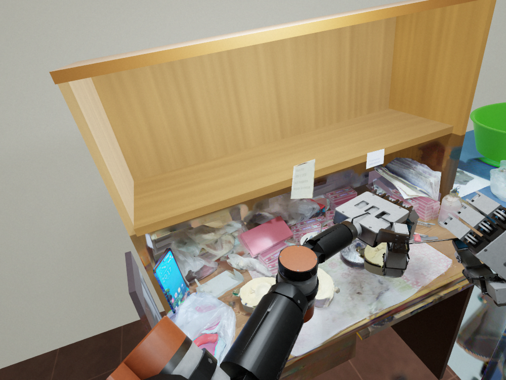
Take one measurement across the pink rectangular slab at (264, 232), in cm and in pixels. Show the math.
Real size ≈ 7.8 cm
Edges: (261, 224), (272, 247)
Apparent size = √((272 - 261)² + (247 - 224)²) = 25 px
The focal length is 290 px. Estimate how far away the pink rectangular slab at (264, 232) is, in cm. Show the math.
Depth = focal length · real size / apparent size = 290 · 7.8 / 25 = 90.5 cm
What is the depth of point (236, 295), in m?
0.704
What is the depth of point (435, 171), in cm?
87.8
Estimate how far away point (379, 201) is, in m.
0.618
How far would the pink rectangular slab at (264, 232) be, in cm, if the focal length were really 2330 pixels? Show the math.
Depth = focal length · real size / apparent size = 2330 · 7.8 / 25 = 727.0 cm
